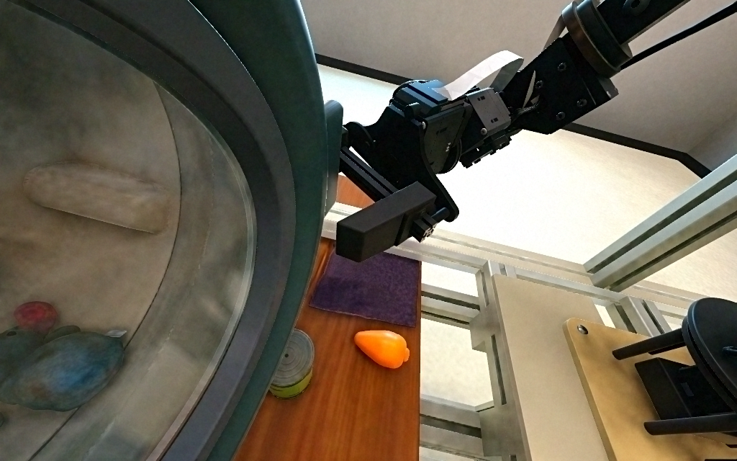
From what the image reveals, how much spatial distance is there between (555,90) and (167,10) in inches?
7.64

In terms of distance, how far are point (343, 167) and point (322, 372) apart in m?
0.21

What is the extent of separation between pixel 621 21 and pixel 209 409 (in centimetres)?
27.4

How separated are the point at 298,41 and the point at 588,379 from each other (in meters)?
0.29

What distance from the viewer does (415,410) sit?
0.807 ft

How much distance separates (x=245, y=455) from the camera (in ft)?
0.67

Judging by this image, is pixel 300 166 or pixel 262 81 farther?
pixel 300 166

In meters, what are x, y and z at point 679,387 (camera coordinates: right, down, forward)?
(0.225, 0.113, 0.185)

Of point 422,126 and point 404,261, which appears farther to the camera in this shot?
point 404,261

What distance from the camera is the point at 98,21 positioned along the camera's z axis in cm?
3.8

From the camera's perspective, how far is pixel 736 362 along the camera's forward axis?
0.15m

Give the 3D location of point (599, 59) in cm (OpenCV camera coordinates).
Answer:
(12.4, -9.1, 13.6)

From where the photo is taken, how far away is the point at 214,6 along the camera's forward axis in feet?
0.16

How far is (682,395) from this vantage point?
0.18 meters

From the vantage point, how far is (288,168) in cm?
9.6

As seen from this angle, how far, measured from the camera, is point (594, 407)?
195 mm

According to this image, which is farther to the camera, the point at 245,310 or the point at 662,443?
the point at 662,443
